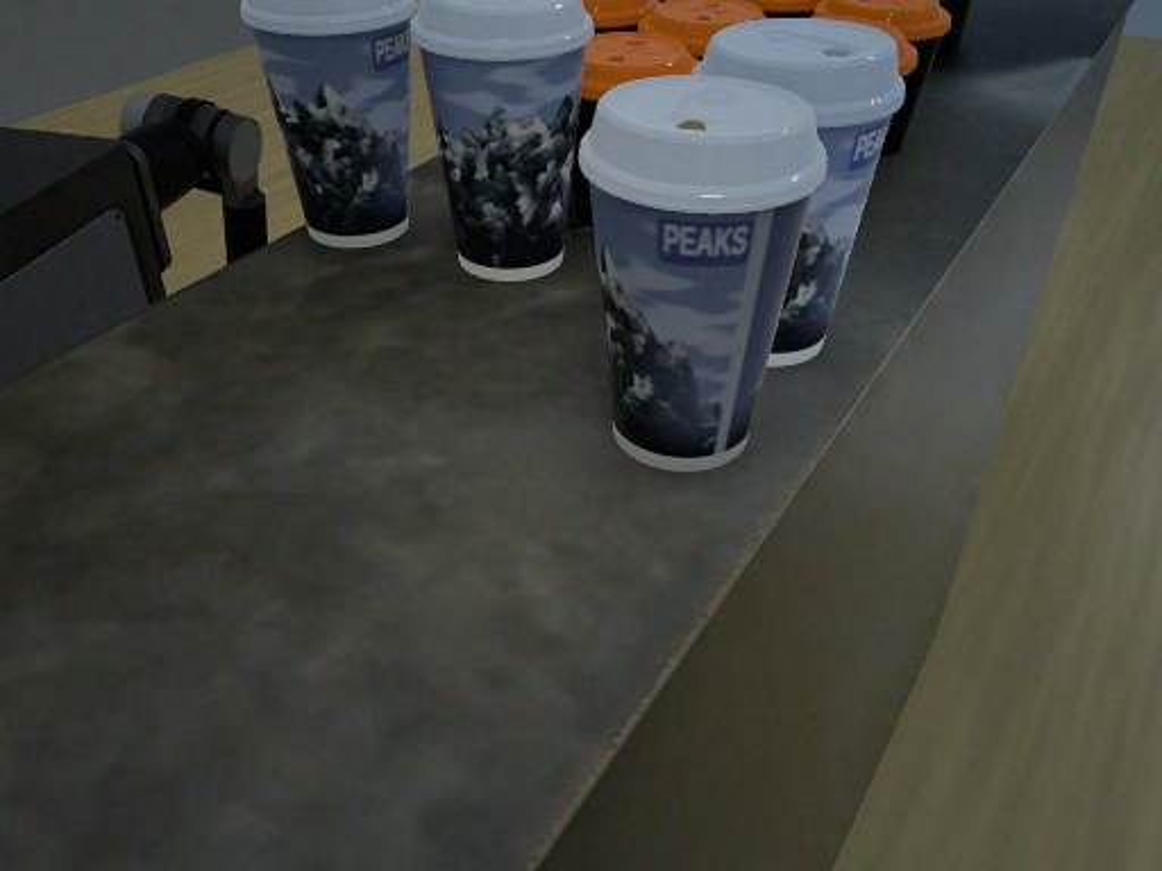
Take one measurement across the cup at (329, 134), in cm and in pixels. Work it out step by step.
Actual size ≈ 7.1 cm
Opposite edges: (281, 137), (410, 131)
Size in the image = √((410 - 281)² + (137 - 131)²) = 129 px
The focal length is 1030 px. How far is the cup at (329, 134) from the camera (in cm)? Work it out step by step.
Depth = focal length × actual size / size in the image = 1030 × 7.1 / 129 = 56.7 cm
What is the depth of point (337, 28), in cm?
51.6
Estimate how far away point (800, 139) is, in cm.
35.5
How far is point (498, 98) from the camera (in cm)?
50.0
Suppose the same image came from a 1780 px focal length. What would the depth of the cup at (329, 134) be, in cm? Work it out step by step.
Depth = focal length × actual size / size in the image = 1780 × 7.1 / 129 = 98.0 cm
